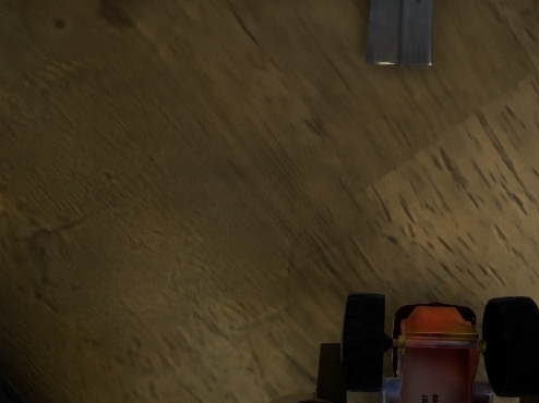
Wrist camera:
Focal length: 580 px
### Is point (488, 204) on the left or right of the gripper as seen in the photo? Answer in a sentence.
It's right for point (488, 204).

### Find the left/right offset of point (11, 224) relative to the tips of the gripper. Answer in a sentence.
That's 13.2 centimeters left.

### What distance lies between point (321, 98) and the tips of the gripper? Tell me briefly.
Looks like 8.9 centimeters.

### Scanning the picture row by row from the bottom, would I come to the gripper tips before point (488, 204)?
Yes.

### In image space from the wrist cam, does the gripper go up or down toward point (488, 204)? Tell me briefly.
Looks like up.

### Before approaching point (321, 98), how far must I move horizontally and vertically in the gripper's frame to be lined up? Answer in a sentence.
Shift 3.2 centimeters left and 7.8 centimeters up.

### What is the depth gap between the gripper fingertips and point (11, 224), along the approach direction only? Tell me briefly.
Looks like 2.8 centimeters.

